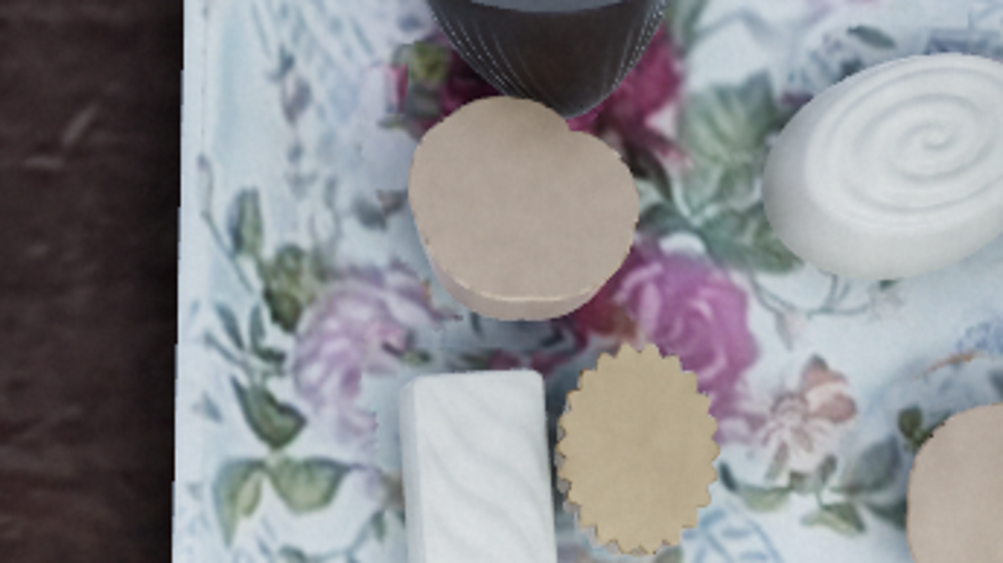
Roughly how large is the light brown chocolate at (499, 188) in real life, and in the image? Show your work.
Physical span ≈ 3.0 cm
Endpoints: (436, 125), (599, 288)
Span in the image = sqrt((599 - 436)^2 + (288 - 125)^2) = 231 px
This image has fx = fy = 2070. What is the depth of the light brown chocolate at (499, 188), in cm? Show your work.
Distance from the camera = focal length * physical span / span in the image = 2070 * 3.0 / 231 = 26.9 cm
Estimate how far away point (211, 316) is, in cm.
26.0
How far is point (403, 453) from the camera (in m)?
0.27
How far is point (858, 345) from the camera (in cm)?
28.0
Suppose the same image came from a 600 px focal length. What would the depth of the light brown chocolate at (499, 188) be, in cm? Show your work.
Distance from the camera = focal length * physical span / span in the image = 600 * 3.0 / 231 = 7.8 cm
